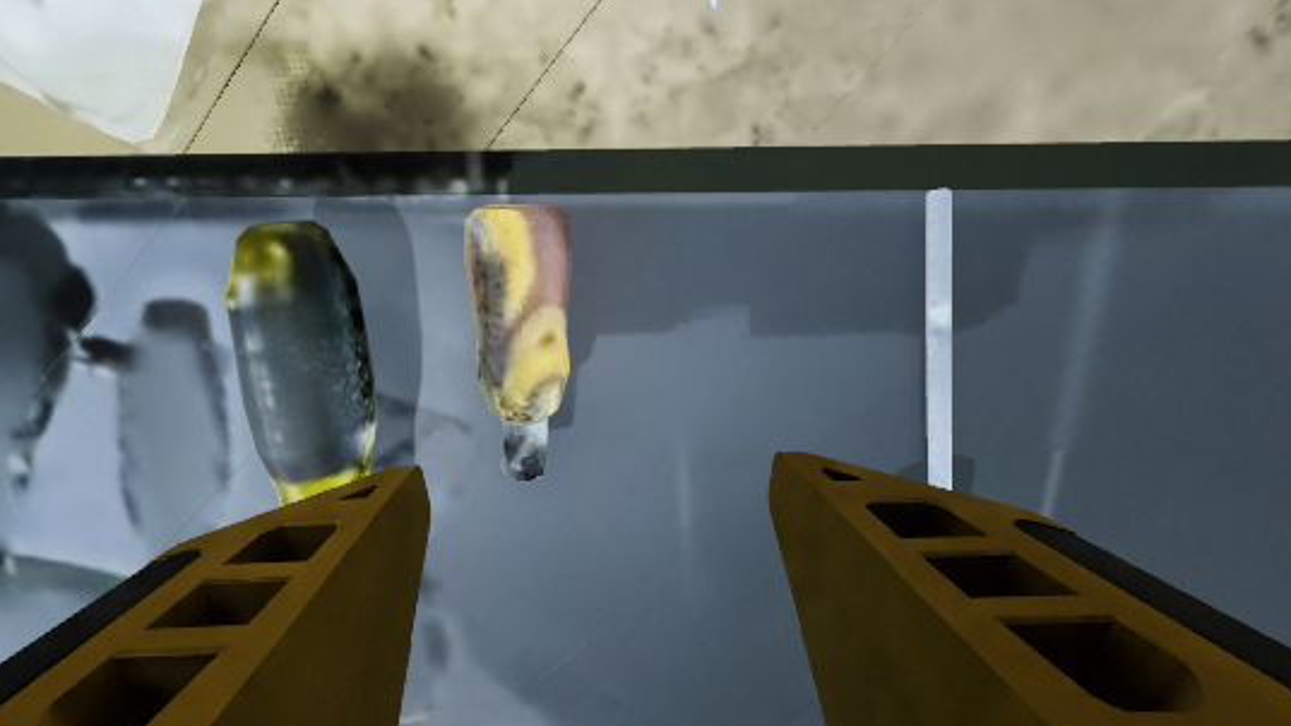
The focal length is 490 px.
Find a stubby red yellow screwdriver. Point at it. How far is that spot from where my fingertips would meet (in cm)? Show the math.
Where the fingertips would meet: pixel (598, 478), depth ≈ 9.4 cm
Stubby red yellow screwdriver: pixel (501, 253), depth ≈ 12.3 cm
Ahead = object depth - fingertip depth = 12.3 - 9.4 = 2.9 cm
Right of the fingertips ≈ -2.3 cm
Down from the fingertips ≈ -4.5 cm
Total distance = √(ahead² + right² + down²) = √(2.9² + (-2.3)² + (-4.5)²) = 5.8 cm
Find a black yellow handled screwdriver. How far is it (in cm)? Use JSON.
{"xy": [306, 381], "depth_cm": 13.3}
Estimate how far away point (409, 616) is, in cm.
8.3
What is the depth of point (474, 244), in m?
0.13
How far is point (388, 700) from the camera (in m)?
0.07
